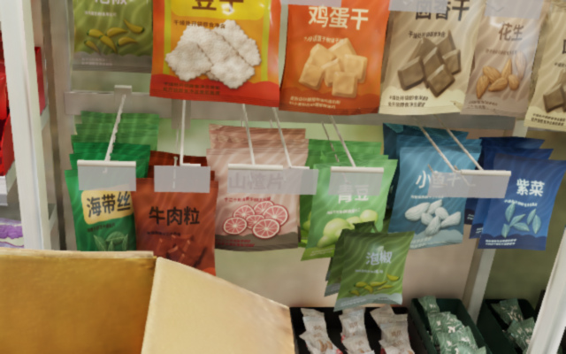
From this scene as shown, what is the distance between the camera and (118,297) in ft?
2.49

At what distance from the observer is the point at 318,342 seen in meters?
1.33

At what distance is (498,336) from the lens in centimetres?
140.7

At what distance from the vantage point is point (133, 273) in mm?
748

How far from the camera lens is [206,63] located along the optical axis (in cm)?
92.4

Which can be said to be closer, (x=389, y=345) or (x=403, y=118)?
(x=403, y=118)

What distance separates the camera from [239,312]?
72.0cm

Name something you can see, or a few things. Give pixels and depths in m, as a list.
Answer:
- small packet (390,342): 1.358 m

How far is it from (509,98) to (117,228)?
64.9 cm

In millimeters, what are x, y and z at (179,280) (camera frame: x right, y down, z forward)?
(-112, 112, 717)

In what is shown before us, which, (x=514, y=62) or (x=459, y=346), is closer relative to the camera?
(x=514, y=62)

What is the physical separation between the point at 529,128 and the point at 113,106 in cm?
80.2

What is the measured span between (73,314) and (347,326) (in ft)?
2.44

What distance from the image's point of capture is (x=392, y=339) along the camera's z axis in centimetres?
136.0

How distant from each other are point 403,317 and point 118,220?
0.68 metres

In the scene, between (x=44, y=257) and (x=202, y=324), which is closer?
(x=202, y=324)

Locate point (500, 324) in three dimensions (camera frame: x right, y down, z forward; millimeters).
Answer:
(505, 341, 1528)

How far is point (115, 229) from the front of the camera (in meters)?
1.03
